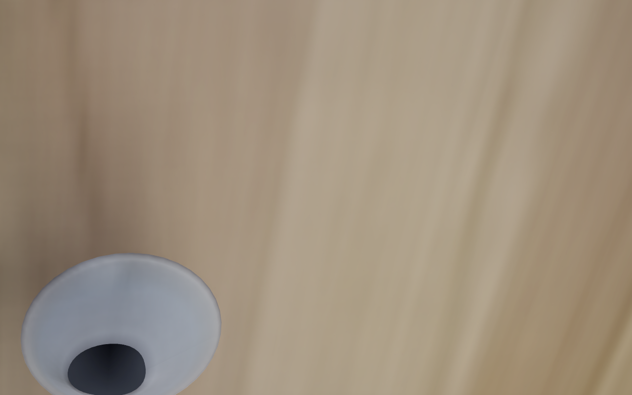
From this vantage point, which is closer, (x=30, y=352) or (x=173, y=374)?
(x=30, y=352)

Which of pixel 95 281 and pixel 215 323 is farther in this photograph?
pixel 215 323

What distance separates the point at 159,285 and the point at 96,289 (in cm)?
2.1

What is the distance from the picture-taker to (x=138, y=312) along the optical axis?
0.844 feet

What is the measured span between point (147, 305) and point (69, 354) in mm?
32

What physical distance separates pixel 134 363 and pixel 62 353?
0.025 meters

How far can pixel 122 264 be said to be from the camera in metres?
0.247

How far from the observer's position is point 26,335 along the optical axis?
0.250m

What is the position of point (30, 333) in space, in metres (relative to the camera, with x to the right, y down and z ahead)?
(-0.096, 0.046, 0.250)

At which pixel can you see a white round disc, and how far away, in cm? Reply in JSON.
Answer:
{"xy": [153, 316], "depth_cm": 26.0}

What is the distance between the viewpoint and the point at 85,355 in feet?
0.855

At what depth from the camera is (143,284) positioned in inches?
9.95

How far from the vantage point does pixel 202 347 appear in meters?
0.272

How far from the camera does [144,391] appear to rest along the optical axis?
0.899 ft

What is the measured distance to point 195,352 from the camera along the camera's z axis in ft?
0.892

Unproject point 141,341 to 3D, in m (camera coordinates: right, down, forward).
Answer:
(-0.062, 0.051, 0.263)

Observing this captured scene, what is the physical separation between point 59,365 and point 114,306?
0.030m
